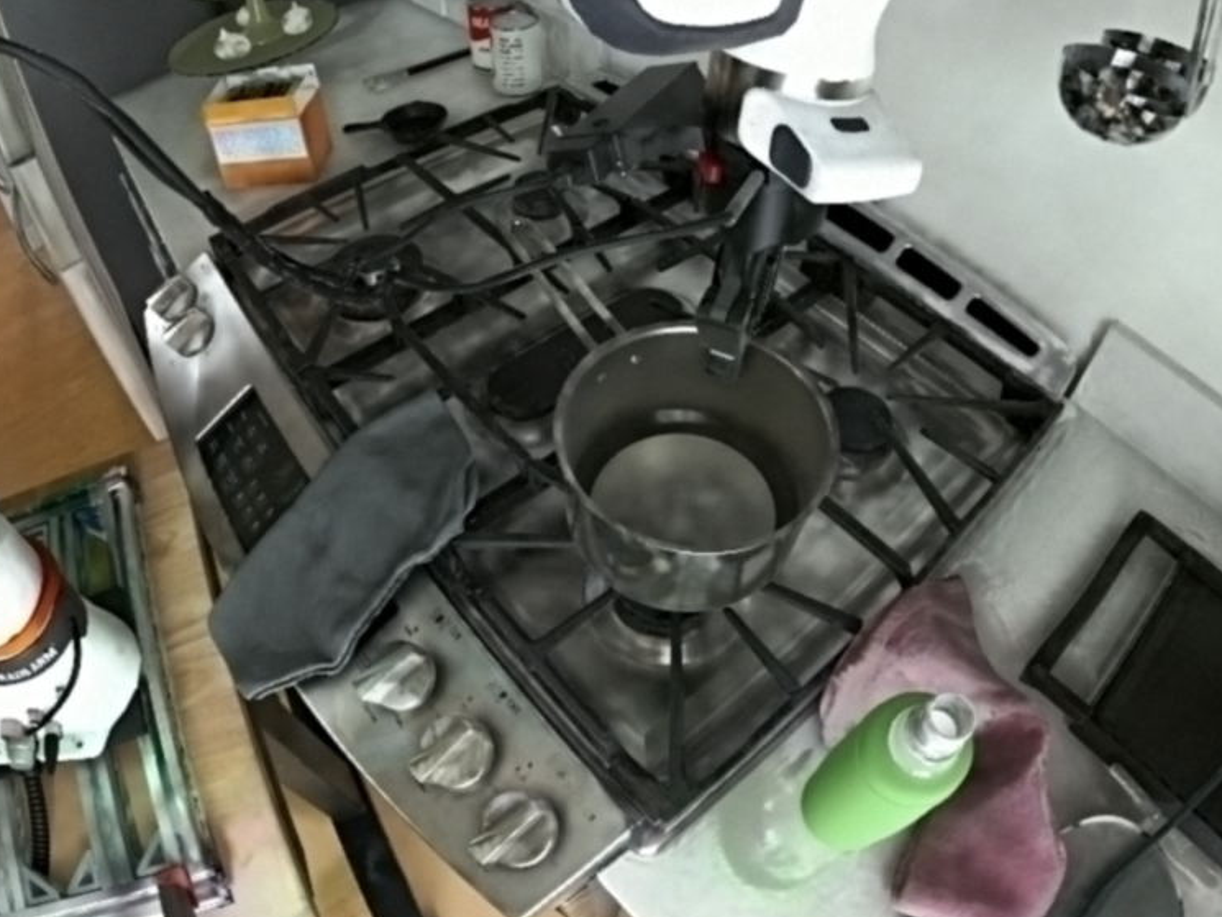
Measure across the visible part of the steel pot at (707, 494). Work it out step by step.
Real span ≈ 17.3 cm
Edge pixels: (554, 447), (833, 408)
Span in the image = √((833 − 554)² + (447 − 408)²) = 282 px
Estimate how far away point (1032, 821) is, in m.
0.390
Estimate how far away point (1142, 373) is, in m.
0.645
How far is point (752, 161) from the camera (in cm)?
42.4
